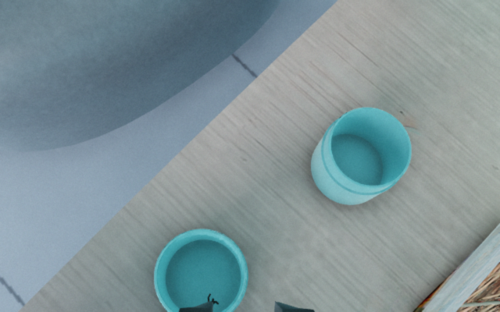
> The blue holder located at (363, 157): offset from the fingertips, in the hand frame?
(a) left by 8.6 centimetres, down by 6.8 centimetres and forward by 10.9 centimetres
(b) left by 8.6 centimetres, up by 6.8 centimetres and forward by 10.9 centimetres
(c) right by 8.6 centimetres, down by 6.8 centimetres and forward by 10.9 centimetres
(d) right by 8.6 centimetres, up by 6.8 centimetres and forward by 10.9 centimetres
d
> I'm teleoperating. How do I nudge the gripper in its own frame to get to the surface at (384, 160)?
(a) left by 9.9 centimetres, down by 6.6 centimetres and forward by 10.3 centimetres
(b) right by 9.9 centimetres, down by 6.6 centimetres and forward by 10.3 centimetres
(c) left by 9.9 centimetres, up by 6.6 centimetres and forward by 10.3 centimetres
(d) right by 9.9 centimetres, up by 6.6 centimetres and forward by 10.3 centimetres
d
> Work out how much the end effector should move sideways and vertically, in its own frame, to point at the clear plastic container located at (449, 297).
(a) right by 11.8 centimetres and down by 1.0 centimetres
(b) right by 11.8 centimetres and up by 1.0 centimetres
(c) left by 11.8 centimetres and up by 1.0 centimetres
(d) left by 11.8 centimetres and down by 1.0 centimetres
a
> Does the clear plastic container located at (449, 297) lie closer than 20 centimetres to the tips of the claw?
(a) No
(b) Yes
b
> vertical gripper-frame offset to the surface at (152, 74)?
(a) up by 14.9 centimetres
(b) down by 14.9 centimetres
a
